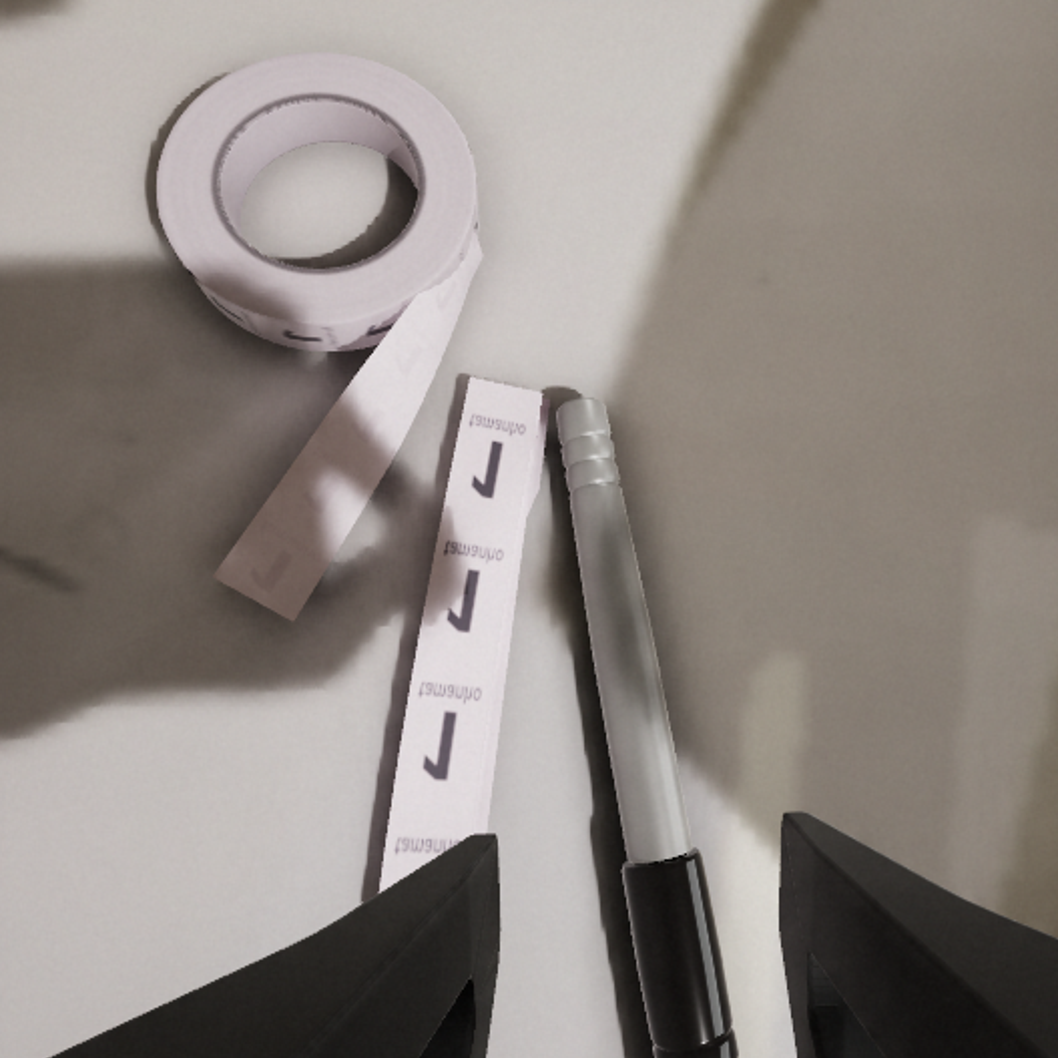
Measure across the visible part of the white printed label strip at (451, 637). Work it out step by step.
Actual size ≈ 1.7 cm
Edge pixels: (419, 633), (509, 646)
Apparent size = √((509 − 419)² + (646 − 633)²) = 91 px
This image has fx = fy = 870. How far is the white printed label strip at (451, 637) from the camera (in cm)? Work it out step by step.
Depth = focal length × actual size ÷ apparent size = 870 × 1.7 ÷ 91 = 16.3 cm
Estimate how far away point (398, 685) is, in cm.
16.5
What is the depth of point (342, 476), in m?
0.159
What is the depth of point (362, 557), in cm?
17.0
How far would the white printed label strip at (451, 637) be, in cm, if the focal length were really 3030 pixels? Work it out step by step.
Depth = focal length × actual size ÷ apparent size = 3030 × 1.7 ÷ 91 = 56.6 cm
